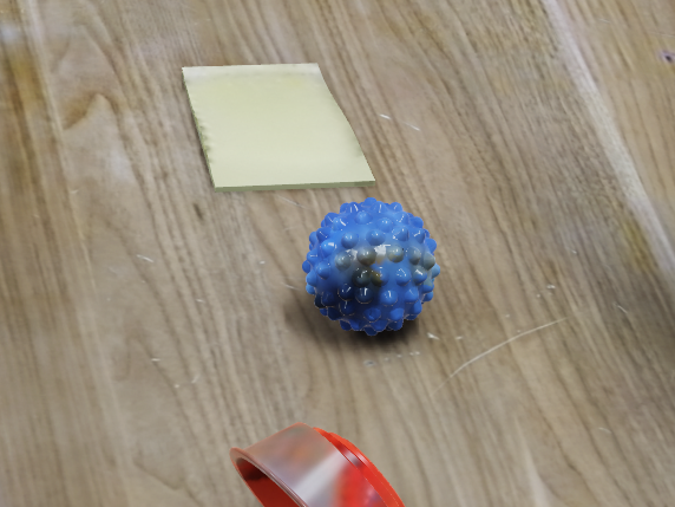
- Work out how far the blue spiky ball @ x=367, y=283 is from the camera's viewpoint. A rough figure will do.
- 1.6 m.
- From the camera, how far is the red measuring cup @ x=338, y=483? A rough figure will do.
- 1.4 m.
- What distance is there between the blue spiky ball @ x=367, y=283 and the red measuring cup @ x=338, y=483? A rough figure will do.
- 0.2 m.
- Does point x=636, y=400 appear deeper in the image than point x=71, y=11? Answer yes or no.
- No.
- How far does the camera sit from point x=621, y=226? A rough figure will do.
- 1.7 m.
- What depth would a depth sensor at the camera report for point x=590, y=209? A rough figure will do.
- 1.7 m.
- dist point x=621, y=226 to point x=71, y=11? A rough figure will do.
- 0.3 m.
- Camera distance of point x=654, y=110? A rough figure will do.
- 1.8 m.
